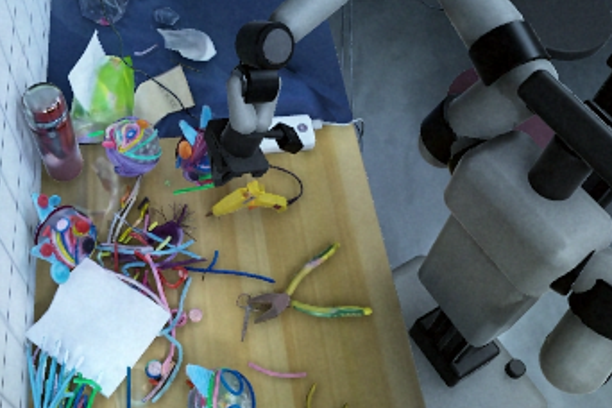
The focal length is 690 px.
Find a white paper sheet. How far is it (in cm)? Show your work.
Location: (111, 328)
Endpoints: (55, 295), (139, 356)
Span in pixels = √((139 − 55)² + (356 − 295)²) = 104 px
Real span ≈ 17.0 cm
Depth = focal length × real span / span in pixels = 690 × 17.0 / 104 = 112.8 cm
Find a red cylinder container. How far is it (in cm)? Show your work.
Location: (52, 140)
Endpoints: (41, 155), (76, 142)
Span in pixels = √((76 − 41)² + (155 − 142)²) = 37 px
Real span ≈ 6.5 cm
Depth = focal length × real span / span in pixels = 690 × 6.5 / 37 = 121.2 cm
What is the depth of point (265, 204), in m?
1.228
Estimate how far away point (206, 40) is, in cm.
146.0
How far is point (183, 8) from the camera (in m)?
1.549
